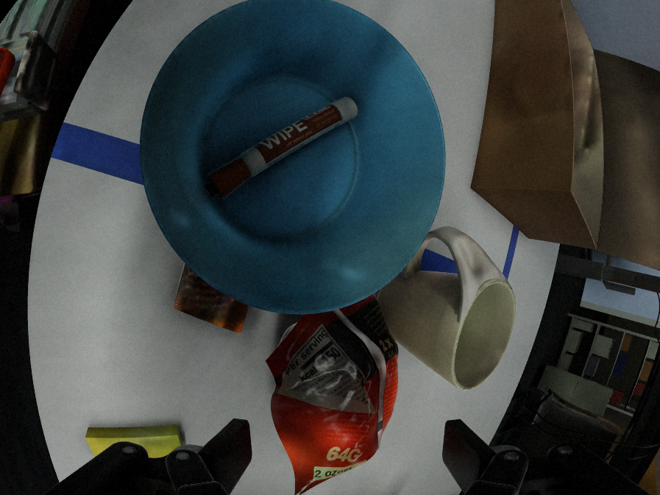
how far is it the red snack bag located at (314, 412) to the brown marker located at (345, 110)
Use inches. 7.9
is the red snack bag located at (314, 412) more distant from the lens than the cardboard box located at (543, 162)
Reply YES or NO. NO
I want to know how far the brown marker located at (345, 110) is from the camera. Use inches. 7.5
